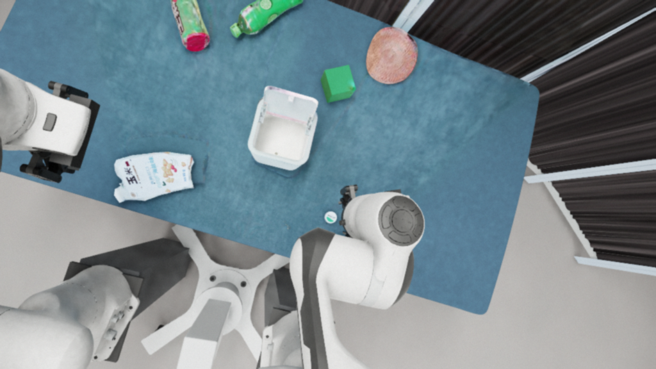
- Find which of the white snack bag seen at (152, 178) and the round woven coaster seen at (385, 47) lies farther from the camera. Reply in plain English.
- Between the white snack bag seen at (152, 178) and the round woven coaster seen at (385, 47), the greater distance from the camera belongs to the round woven coaster.
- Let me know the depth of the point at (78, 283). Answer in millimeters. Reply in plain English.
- The point at (78, 283) has a depth from the camera of 724 millimetres.
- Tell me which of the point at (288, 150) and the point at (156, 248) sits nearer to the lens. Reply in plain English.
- In this photo, of the point at (288, 150) and the point at (156, 248), the one closer to the camera is the point at (288, 150).
